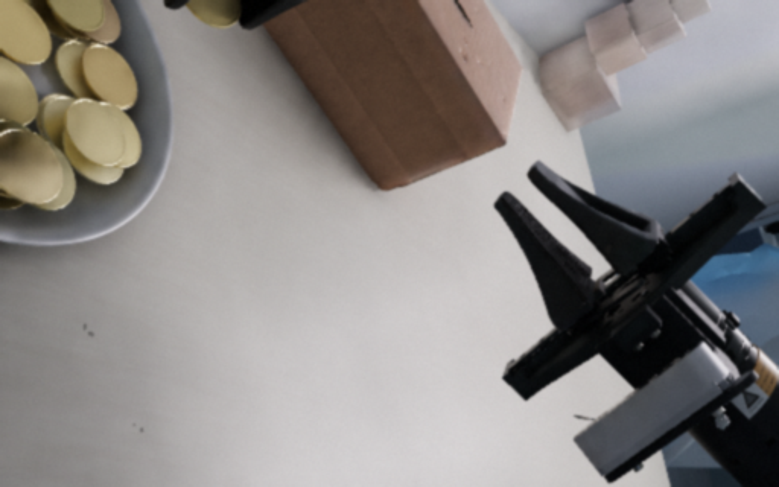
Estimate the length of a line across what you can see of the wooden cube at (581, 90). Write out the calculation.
Physical span: about 11.0 cm
Opposite edges: (561, 47), (595, 120)
Span in pixels = sqrt((595 - 561)^2 + (120 - 47)^2) = 81 px
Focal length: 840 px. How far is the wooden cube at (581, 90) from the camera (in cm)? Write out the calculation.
Distance = focal length * physical span / span in pixels = 840 * 11.0 / 81 = 114.1 cm
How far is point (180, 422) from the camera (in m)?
0.396
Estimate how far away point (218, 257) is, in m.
0.458
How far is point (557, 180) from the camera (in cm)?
44.3
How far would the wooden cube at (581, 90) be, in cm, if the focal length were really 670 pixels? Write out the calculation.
Distance = focal length * physical span / span in pixels = 670 * 11.0 / 81 = 91.0 cm
